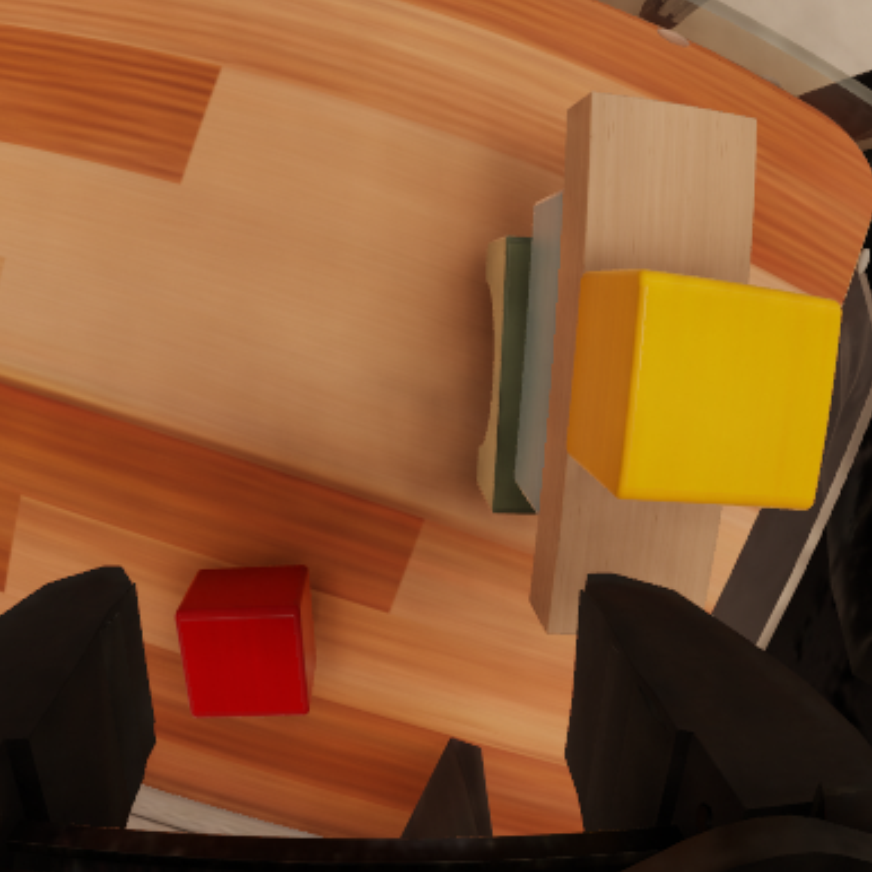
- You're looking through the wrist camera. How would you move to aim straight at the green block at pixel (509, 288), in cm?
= right 3.0 / up 4.2
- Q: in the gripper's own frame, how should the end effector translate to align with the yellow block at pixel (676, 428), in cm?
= right 4.0 / up 2.8
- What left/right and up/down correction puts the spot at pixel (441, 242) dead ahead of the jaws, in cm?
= right 1.8 / up 5.2
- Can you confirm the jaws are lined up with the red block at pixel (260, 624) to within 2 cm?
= nope
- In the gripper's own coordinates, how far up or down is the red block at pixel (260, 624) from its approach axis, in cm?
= down 3.2
